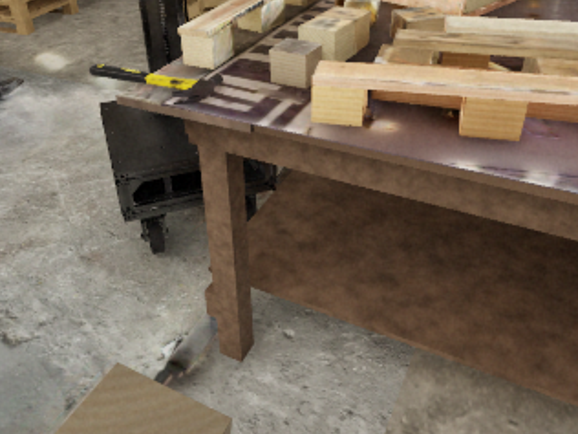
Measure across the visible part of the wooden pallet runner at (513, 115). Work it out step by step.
True span ~ 11.0 cm
Edge pixels: (512, 140), (517, 73)
Apparent span = sqrt((517 - 512)**2 + (140 - 73)**2) = 67 px
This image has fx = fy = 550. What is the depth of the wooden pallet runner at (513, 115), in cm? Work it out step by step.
Depth = focal length * true span / apparent span = 550 * 11.0 / 67 = 90.3 cm
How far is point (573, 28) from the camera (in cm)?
107.3
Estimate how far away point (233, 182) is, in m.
1.240
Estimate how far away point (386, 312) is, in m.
1.353
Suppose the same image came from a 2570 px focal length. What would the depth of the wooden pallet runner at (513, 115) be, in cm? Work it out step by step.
Depth = focal length * true span / apparent span = 2570 * 11.0 / 67 = 421.9 cm
